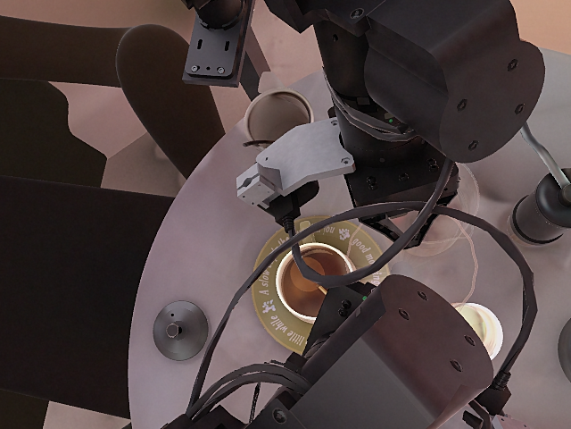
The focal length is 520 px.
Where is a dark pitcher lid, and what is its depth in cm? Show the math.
Position in the image: (177, 320)
Opposite edges: (159, 351), (201, 309)
Size in the image = √((201 - 159)² + (351 - 309)²) = 59 px
Actual size ≈ 7.4 cm
Depth = focal length × actual size / size in the image = 520 × 7.4 / 59 = 65.2 cm
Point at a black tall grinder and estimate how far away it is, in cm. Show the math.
Position in the image: (547, 200)
Opposite edges: (528, 194), (564, 232)
Size in the image = √((564 - 528)² + (232 - 194)²) = 52 px
Actual size ≈ 4.8 cm
Depth = focal length × actual size / size in the image = 520 × 4.8 / 52 = 48.0 cm
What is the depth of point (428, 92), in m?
0.218
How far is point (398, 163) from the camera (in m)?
0.328
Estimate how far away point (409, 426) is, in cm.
17.5
